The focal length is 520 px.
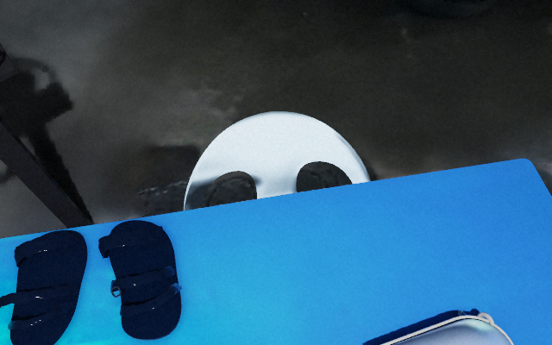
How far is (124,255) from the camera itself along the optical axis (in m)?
0.783

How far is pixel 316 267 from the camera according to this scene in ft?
2.548

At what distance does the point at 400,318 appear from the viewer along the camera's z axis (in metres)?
0.737

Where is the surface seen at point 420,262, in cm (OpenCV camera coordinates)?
(21.6, 13.4, 77.6)

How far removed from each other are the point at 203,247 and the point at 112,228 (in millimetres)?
148

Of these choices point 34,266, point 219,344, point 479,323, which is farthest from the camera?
point 34,266

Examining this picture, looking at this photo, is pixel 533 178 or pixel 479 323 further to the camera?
pixel 533 178

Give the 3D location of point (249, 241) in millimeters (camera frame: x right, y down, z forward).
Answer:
(-40, 105, 800)

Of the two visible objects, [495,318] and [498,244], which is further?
[498,244]

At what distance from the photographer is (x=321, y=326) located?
0.735 metres

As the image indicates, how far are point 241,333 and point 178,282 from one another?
12.1cm

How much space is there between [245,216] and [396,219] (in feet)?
0.774

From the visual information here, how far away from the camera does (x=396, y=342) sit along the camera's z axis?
0.667 metres

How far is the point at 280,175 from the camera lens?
1.010 metres

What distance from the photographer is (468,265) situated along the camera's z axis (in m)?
0.772

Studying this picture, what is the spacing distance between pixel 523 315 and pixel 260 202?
41.7 cm

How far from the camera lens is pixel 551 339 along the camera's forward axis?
28.27 inches
